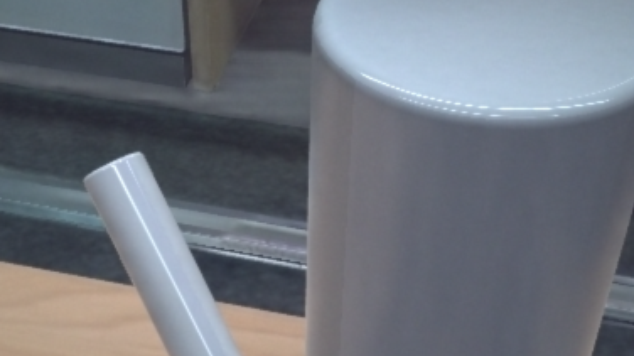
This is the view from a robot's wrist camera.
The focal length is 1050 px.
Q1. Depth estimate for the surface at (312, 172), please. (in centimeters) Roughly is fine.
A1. 7 cm

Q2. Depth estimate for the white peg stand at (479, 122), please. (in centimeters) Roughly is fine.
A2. 5 cm

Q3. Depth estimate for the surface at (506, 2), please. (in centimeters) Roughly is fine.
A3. 6 cm

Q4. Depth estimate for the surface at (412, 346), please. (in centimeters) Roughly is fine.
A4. 6 cm

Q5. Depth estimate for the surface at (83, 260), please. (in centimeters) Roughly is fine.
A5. 129 cm

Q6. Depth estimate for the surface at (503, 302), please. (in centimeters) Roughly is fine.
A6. 6 cm

